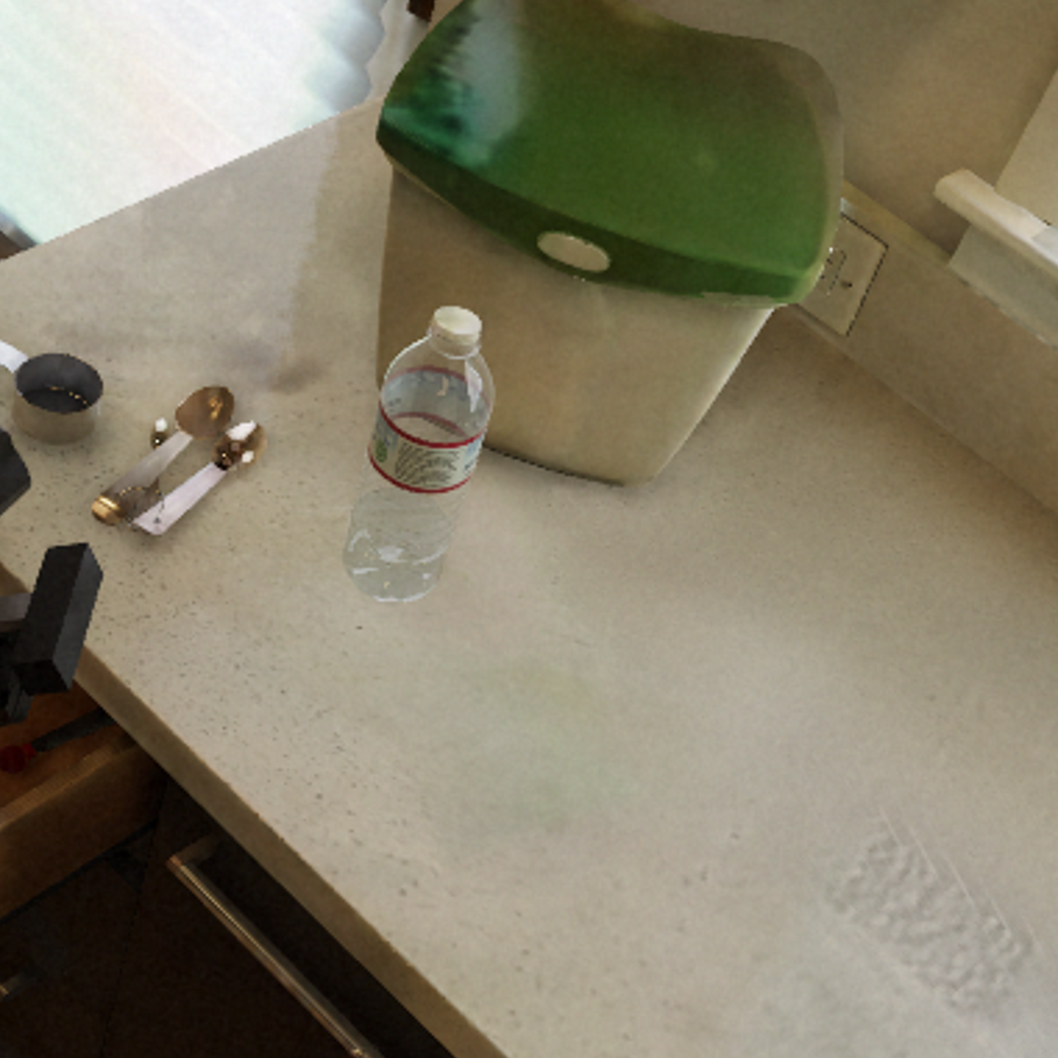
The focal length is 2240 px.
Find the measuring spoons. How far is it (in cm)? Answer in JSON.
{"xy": [196, 421], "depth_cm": 143.3}
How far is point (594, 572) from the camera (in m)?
1.411
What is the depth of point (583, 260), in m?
1.295
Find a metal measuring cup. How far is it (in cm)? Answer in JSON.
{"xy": [59, 407], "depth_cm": 142.2}
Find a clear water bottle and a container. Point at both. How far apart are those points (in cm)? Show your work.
Clear water bottle: pixel (432, 471), depth ≈ 127.3 cm
Container: pixel (586, 146), depth ≈ 131.3 cm
Gap in the image plane ≈ 21.7 cm
Depth gap = 131.3 - 127.3 = 4.0 cm
Straight-line distance = √(gap in the image plane² + depth gap²) = √(21.7² + 4.0²) = 22.1 cm
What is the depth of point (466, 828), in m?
1.265
